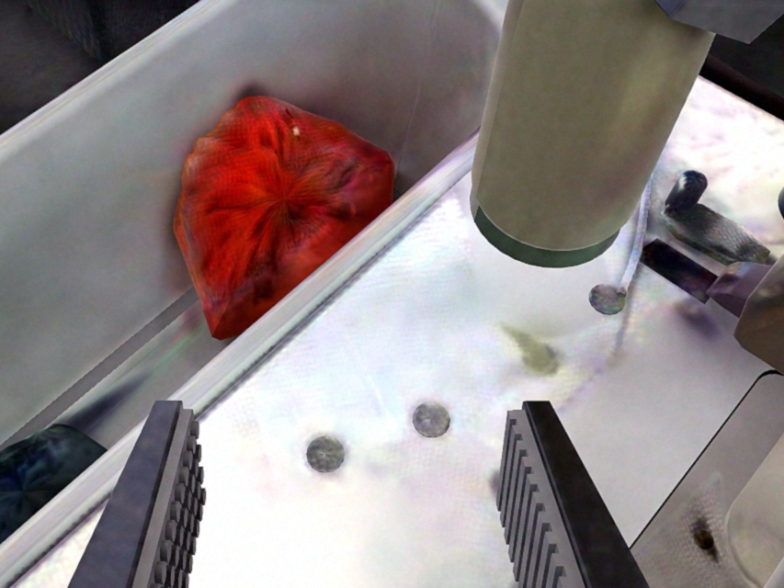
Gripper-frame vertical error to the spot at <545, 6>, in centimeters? up: 7.4
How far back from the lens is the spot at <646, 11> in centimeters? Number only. 12.8
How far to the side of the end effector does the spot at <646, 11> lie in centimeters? right: 4.6
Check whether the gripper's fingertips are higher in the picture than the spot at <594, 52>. no
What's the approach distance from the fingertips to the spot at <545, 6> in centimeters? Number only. 2.5
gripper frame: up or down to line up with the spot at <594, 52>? up
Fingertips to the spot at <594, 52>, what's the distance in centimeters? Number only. 8.1
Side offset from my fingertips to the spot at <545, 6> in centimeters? right: 3.3
